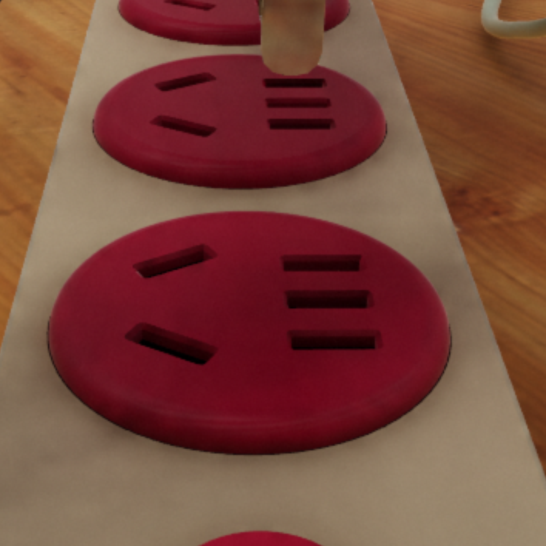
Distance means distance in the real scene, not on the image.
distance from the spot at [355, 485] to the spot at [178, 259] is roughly 0.03m
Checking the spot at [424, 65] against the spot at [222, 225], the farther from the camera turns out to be the spot at [424, 65].
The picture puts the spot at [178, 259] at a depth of 0.11m.
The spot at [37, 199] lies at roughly 0.19m from the camera.
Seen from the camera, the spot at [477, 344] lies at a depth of 0.11m.
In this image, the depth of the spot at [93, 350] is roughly 0.10m.
